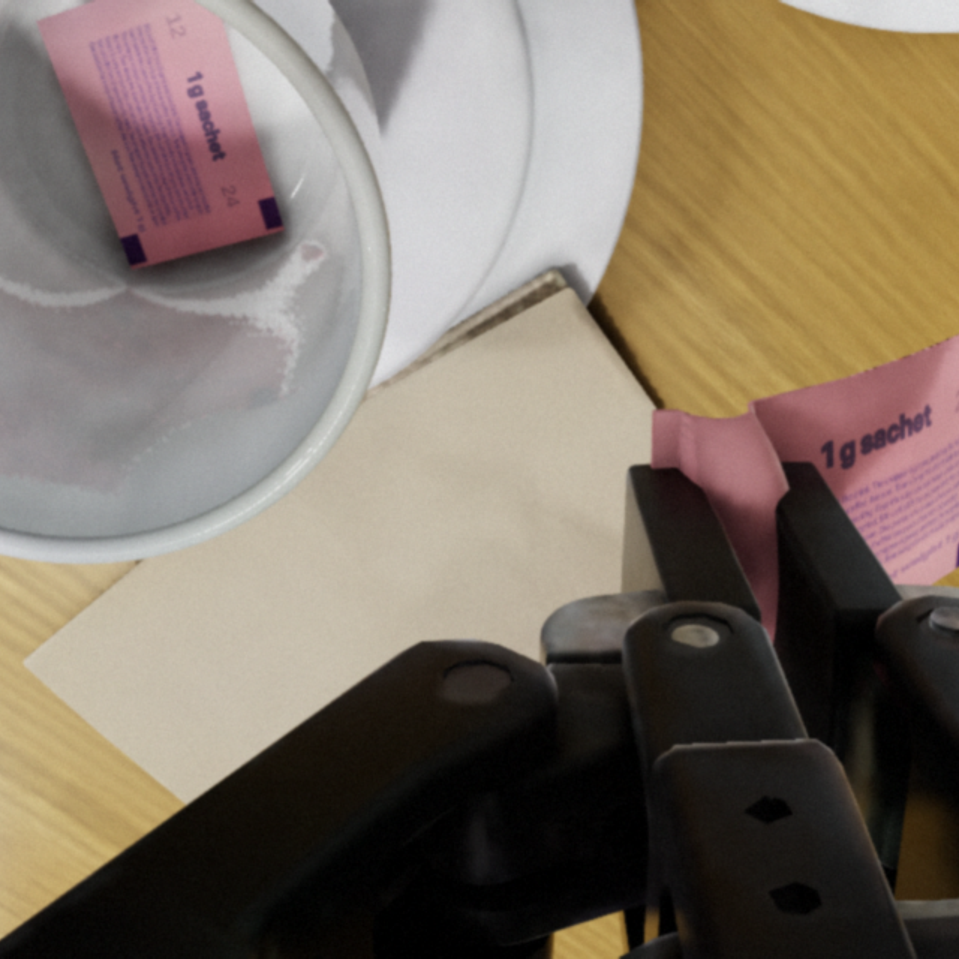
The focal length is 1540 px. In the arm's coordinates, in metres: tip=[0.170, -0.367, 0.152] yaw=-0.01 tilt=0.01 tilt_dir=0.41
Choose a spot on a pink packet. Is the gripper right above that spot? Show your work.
Pink packet: pixel (143, 66)
Spot straight below the gripper: (554, 182)
Gap right in the picture ≈ -0.084 m
Gap up in the picture ≈ 0.028 m
Picture right, in the arm's axes = (cos(yaw), sin(yaw)) = (cos(-0.01), sin(-0.01)) = (1.000, -0.010)
Picture up, in the arm's axes = (-sin(yaw), cos(yaw)) = (0.010, 1.000)
Move = gap right × picture right + gap up × picture up = -0.084 × (1.000, -0.010) + 0.028 × (0.010, 1.000) = (-0.084, 0.029) m
New position = tip + move = (0.170, -0.367) + (-0.084, 0.029) = (0.086, -0.338) m
Distance to move = √((-0.084)² + 0.029²) = 0.089 m
Lined up (within 0.02 m)? 0.089 ≥ 0.02, so no
